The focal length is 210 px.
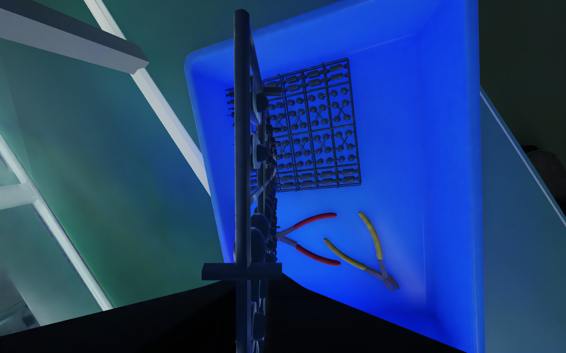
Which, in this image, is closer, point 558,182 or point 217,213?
point 217,213

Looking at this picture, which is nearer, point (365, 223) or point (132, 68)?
point (365, 223)

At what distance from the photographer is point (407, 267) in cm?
31.4

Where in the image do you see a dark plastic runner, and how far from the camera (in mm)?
(251, 260), 38 mm

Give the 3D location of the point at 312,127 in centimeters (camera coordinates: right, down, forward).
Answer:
(4.4, -7.5, 31.7)

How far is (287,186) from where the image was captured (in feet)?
1.069

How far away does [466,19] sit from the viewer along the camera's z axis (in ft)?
0.616

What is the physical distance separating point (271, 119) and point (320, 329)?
0.312 m

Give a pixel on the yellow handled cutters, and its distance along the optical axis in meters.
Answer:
(378,246), 0.311 meters

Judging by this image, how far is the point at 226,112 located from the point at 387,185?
26.6cm

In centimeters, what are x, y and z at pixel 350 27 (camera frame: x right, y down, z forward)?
(7.7, -17.1, 23.9)

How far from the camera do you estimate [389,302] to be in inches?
13.05

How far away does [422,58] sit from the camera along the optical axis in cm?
25.9

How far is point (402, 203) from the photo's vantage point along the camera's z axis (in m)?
0.300

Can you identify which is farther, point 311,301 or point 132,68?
point 132,68

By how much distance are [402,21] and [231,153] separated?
0.901 feet

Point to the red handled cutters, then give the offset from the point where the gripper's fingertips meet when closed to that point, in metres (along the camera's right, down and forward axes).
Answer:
(317, 257), offset (0.063, 0.095, 0.271)

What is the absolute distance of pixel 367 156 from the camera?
0.992 ft

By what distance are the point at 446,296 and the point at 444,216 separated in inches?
4.45

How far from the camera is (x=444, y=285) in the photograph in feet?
0.917
